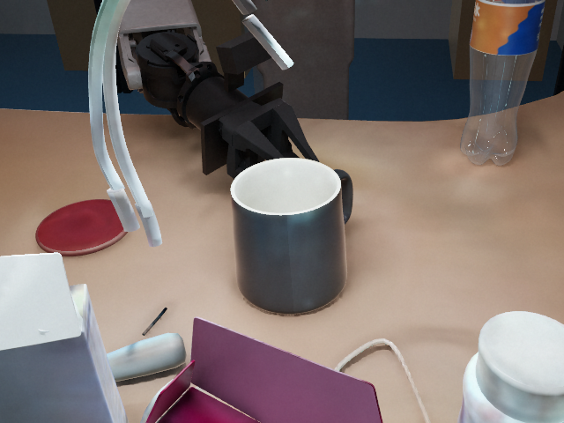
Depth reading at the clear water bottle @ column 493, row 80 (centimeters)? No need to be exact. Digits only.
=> 62
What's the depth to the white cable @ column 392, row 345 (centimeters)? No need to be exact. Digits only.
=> 45
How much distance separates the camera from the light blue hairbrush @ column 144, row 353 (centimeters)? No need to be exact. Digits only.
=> 44
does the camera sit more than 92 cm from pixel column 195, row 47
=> nope
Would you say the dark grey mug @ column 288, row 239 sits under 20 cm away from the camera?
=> nope
